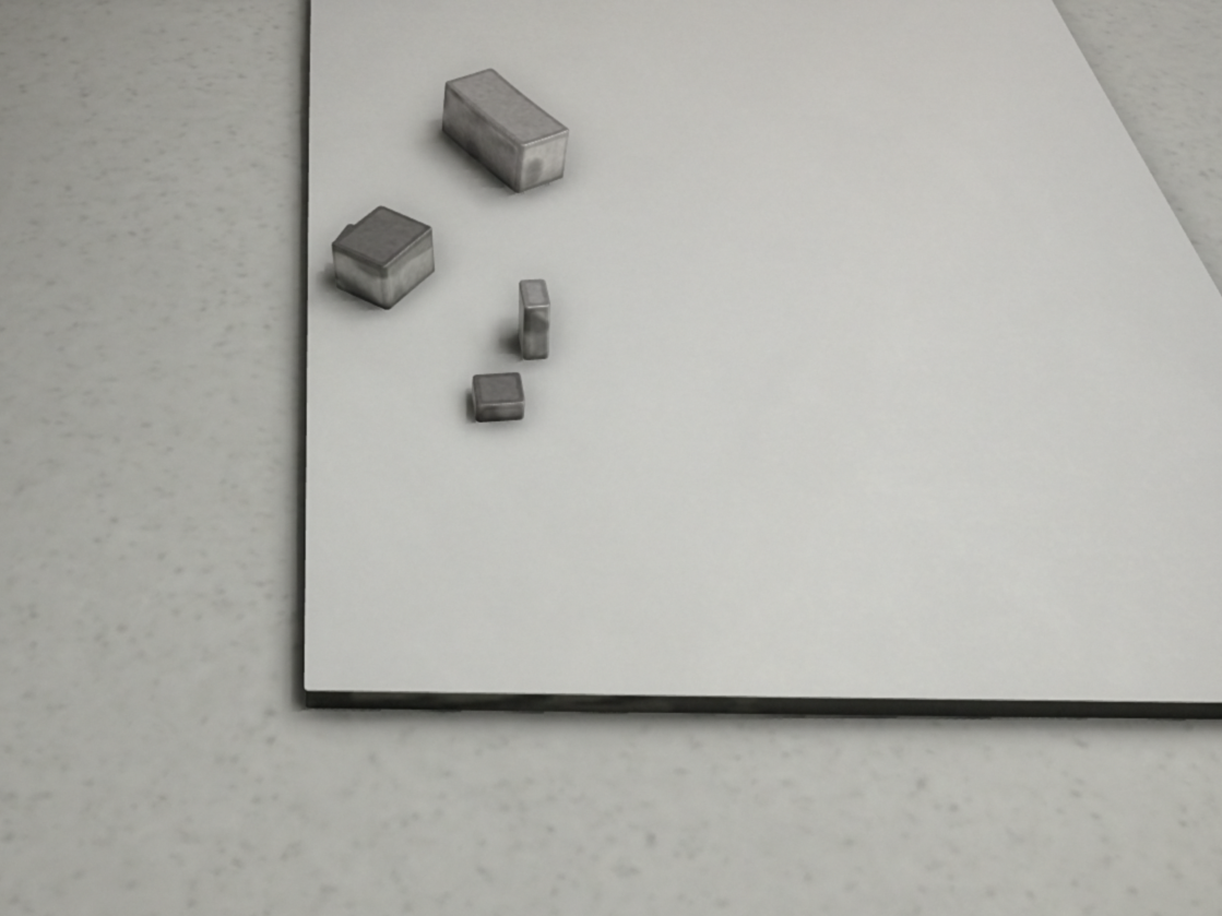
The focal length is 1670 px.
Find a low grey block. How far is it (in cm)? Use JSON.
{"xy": [488, 400], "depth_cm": 48.4}
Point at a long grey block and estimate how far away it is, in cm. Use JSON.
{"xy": [515, 157], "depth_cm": 55.6}
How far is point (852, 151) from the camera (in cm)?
59.8
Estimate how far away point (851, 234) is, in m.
0.56
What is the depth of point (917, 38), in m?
0.66
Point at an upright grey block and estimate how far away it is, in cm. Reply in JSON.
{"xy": [540, 326], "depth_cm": 49.9}
